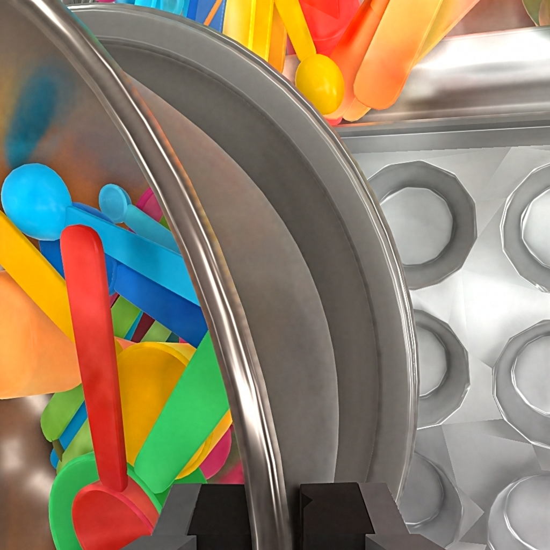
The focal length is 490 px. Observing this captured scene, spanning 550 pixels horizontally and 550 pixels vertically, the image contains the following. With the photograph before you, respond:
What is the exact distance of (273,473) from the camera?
63 millimetres

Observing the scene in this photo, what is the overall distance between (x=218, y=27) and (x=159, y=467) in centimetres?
19.9

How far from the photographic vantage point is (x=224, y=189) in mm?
96

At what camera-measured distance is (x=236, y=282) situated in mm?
79

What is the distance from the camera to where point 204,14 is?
0.239m

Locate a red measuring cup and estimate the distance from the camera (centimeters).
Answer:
(125, 505), 19.5 centimeters

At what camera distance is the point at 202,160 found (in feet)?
0.312

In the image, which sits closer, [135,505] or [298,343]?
[298,343]

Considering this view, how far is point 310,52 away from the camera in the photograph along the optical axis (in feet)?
0.758

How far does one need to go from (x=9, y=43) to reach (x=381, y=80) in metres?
0.145

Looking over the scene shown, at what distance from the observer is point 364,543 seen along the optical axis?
6.8cm

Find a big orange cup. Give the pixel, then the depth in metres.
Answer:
(396,59), 0.210 metres

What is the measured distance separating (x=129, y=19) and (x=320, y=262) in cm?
11.5

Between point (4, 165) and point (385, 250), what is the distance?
155mm

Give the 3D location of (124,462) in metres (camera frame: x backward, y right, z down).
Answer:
(-0.160, -0.049, 0.061)

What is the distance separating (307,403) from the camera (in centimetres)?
9.4

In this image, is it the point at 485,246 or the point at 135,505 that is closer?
the point at 135,505

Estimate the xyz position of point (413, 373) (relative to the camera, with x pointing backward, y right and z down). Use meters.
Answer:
(-0.145, 0.041, 0.029)

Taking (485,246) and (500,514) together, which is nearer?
(485,246)
